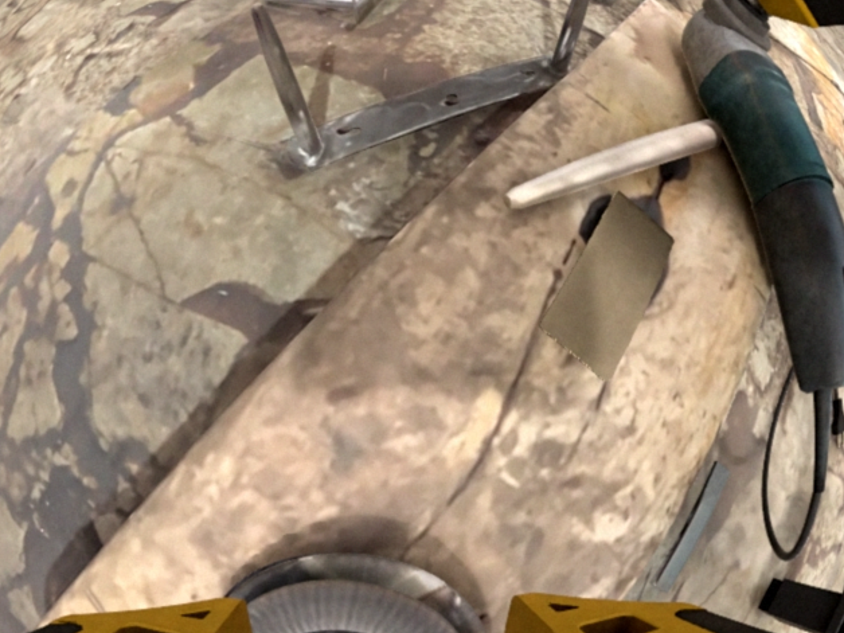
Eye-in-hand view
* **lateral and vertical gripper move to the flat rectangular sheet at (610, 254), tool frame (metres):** right by 0.108 / up by 0.079
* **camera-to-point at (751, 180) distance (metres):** 0.166
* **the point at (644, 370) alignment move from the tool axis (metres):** right by 0.118 / up by 0.029
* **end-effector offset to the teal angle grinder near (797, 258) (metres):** right by 0.223 / up by 0.085 / forward by 0.076
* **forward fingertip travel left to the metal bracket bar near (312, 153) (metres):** 0.288
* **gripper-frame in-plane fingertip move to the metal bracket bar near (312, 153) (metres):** left by 0.048 / up by 0.172
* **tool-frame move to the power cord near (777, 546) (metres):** right by 0.291 / down by 0.110 / forward by 0.086
